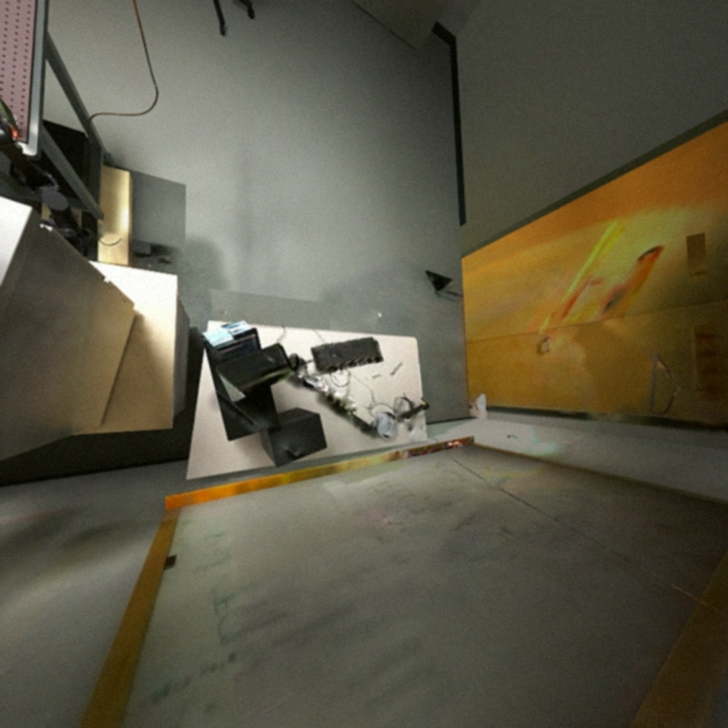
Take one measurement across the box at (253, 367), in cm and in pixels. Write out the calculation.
True size ≈ 12.7 cm
Opposite edges: (248, 354), (263, 388)
Size in the image = √((263 − 248)² + (388 − 354)²) = 37 px
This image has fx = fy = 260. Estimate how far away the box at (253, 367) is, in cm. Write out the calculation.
Depth = focal length × true size ÷ size in the image = 260 × 12.7 ÷ 37 = 89.2 cm
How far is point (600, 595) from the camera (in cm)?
57.1
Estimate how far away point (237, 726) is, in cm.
37.2
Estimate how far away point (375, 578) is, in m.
0.639
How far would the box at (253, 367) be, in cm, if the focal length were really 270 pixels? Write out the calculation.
Depth = focal length × true size ÷ size in the image = 270 × 12.7 ÷ 37 = 92.7 cm
